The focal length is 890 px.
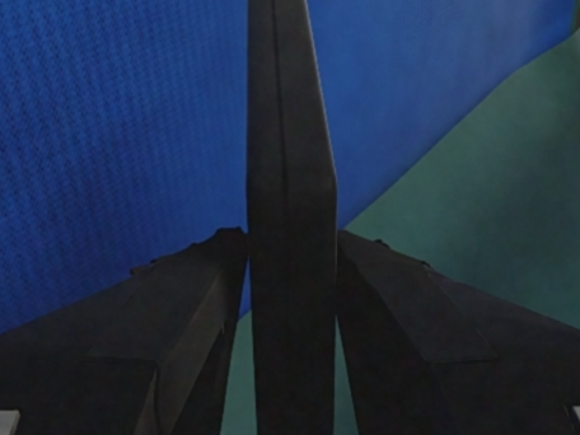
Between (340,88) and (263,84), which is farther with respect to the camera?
(340,88)

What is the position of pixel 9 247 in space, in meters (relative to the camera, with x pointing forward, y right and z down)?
(0.218, -0.069, 0.007)

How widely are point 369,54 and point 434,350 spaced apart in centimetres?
31.0

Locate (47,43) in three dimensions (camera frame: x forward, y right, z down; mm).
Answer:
(214, -58, -42)

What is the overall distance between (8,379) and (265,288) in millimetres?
55

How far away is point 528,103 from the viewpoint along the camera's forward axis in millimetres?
632

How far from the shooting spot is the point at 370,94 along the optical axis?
16.09 inches

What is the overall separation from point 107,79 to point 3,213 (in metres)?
0.05

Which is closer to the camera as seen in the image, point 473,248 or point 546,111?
point 473,248

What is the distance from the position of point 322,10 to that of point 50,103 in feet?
0.50

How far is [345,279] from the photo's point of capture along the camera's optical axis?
0.15 metres

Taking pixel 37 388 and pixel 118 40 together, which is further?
pixel 118 40

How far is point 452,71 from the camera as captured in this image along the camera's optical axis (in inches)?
20.20

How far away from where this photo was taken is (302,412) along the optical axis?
15.7 centimetres

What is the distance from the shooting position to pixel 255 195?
0.440 ft

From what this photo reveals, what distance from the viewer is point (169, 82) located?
263 millimetres

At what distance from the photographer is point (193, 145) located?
0.930 feet
